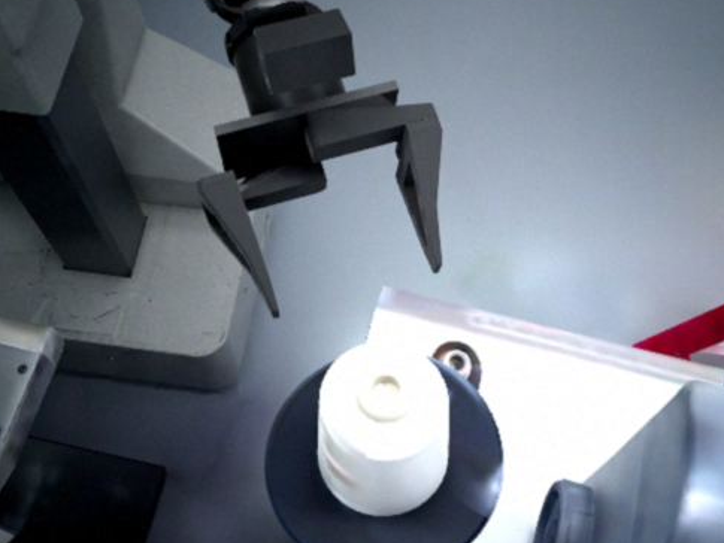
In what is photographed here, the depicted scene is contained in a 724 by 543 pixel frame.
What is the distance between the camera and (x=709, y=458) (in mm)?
492

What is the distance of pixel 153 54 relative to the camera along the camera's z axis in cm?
147.5

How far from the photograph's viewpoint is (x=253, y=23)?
48.6 centimetres

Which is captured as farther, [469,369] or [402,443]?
[469,369]

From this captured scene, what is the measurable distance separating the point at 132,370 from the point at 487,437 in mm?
1202

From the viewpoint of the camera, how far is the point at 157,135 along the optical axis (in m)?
1.447

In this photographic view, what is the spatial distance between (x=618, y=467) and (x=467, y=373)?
151 millimetres

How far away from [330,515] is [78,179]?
88.0 cm

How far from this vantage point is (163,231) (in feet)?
5.182

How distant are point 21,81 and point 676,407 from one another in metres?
0.797

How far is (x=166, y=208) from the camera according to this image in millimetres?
1603

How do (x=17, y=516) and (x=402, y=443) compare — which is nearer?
(x=402, y=443)

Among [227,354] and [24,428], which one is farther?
[227,354]

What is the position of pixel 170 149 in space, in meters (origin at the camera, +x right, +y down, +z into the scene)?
(-0.319, -0.203, 1.465)

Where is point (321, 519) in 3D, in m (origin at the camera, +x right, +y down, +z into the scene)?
(-0.023, 0.140, 0.502)

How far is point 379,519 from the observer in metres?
0.501

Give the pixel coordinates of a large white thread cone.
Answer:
[400, 403]

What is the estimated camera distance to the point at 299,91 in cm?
47.7
